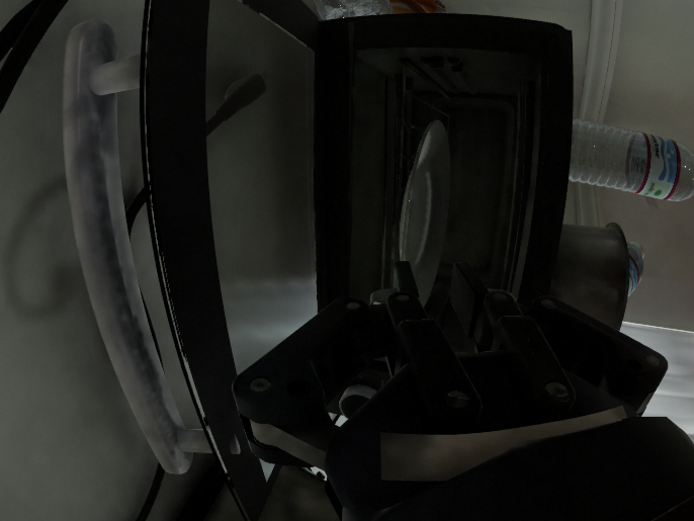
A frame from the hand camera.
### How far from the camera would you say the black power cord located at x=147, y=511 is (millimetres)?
142mm

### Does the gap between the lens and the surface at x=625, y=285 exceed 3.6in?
Yes

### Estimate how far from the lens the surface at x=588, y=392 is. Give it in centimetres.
7.1cm

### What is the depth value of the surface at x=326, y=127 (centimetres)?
23.7cm

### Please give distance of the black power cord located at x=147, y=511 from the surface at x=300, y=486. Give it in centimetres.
10.3cm

